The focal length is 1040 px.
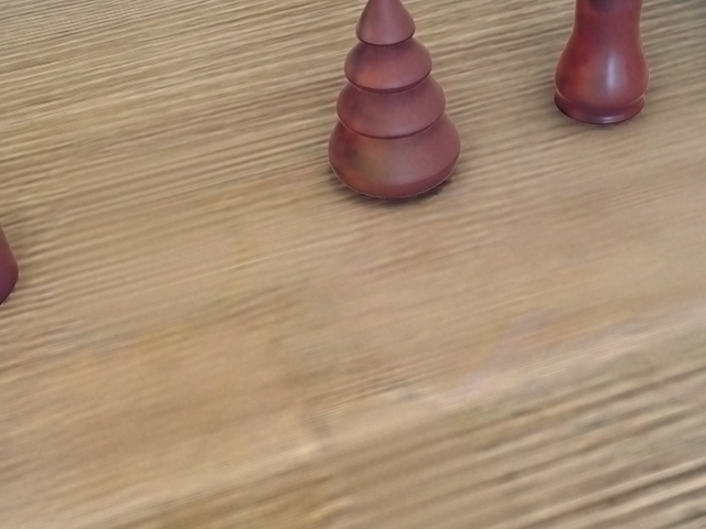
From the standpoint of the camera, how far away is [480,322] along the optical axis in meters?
0.231

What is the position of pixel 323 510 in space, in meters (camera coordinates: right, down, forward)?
(-0.006, 0.047, 0.199)

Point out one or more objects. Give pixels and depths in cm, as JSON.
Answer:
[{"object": "dark red ridged cone", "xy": [389, 108], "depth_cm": 25.0}, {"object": "small red pawn", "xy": [602, 51], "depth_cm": 26.7}]

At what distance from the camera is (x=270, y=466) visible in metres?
0.208

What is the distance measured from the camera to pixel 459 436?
0.209 meters

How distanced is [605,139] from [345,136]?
7.0 centimetres

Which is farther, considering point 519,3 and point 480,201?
point 519,3

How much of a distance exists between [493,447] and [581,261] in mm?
58

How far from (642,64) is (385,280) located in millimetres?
93

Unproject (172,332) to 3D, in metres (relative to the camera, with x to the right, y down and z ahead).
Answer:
(-0.041, 0.016, 0.237)

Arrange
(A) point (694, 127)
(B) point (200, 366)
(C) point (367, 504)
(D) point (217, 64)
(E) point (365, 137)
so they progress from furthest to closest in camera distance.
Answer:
(D) point (217, 64)
(A) point (694, 127)
(E) point (365, 137)
(B) point (200, 366)
(C) point (367, 504)

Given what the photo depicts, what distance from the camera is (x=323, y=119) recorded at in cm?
29.3

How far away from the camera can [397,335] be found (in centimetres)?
23.1

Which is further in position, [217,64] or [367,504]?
[217,64]

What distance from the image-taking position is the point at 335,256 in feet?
0.824

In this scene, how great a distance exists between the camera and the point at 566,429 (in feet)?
0.683

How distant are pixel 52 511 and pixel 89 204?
0.096 meters

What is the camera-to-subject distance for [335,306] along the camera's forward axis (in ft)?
0.783
